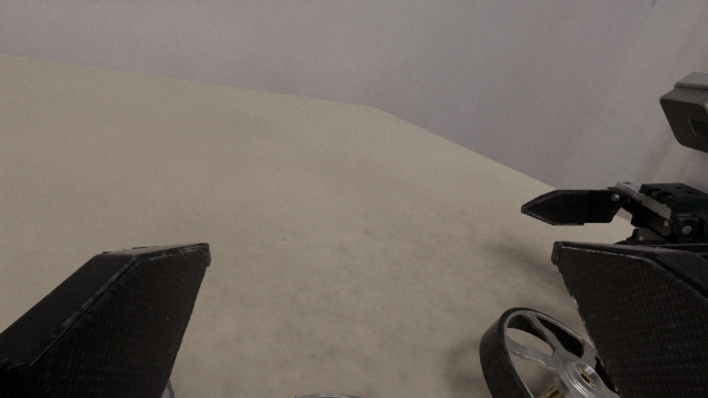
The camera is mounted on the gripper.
**From the camera's point of view, is the surface at (318,324) or the surface at (126,123) farther away?**
The surface at (126,123).

**Please report the distance between the lens and the surface at (257,161). (Unit: cm) Roughly is fine. Say it as you would aloud.**
Forty-two centimetres.

**I want to know how far the surface at (587,272) is from the camera. (Unit: cm) Roughly is fine. Say it as you would aloud.**
Eight centimetres.

